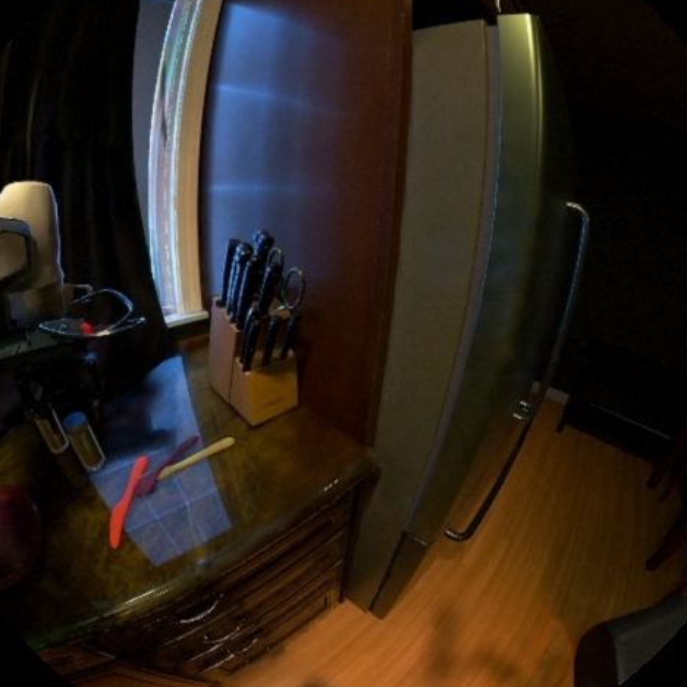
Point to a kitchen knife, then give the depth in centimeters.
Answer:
[241, 264], 38.4 centimeters

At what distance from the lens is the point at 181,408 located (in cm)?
54.3

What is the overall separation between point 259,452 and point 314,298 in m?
0.266

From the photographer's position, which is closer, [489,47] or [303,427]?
[489,47]

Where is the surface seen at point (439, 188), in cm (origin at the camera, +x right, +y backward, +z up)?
(11.3, -31.7, 18.1)

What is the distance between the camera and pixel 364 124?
0.325 meters

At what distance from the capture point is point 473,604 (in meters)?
0.844

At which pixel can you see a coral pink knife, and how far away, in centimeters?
(115,521), 28.7 centimeters

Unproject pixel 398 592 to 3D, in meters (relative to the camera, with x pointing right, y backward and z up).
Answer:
(0.146, -0.632, -0.673)

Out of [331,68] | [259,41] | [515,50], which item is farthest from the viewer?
[259,41]

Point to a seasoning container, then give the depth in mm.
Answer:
(82, 449), 336 mm

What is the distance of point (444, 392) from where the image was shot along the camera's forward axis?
15.53 inches

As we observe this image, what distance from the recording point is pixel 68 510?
276mm

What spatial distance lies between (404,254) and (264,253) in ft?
0.698

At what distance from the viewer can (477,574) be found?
970 millimetres

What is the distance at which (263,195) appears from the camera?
0.511 meters

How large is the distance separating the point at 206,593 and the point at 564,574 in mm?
1502

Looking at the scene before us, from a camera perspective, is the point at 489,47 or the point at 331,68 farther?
the point at 331,68

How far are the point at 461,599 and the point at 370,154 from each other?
145.0 cm

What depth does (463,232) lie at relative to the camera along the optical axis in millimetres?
315
